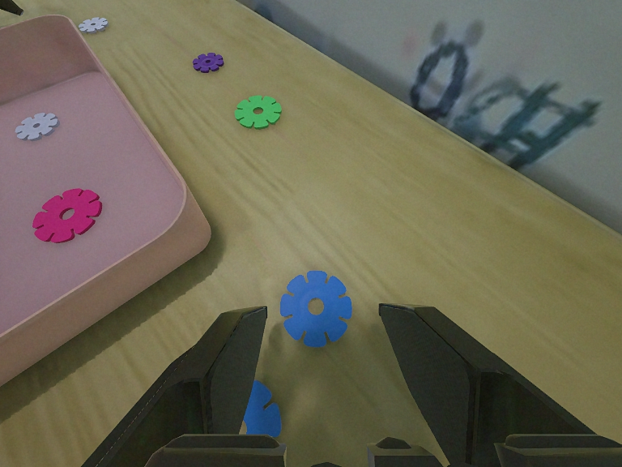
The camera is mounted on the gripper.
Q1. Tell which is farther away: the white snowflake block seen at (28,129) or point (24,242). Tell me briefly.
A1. Looks like the white snowflake block seen at (28,129).

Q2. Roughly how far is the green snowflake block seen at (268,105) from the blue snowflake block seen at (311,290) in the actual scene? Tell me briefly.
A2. Approximately 16.8 cm.

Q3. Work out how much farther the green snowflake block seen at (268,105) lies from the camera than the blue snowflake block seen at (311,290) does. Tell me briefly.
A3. by 6.3 cm

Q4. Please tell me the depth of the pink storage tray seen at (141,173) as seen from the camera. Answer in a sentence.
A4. I'd estimate 15.5 cm.

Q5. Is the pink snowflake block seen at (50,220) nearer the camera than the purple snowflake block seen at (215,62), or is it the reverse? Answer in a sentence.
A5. The pink snowflake block is the nearer one.

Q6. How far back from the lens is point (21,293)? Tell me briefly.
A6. Roughly 12.1 cm.

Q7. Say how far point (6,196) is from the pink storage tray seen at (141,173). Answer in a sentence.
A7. That's roughly 9.4 cm.

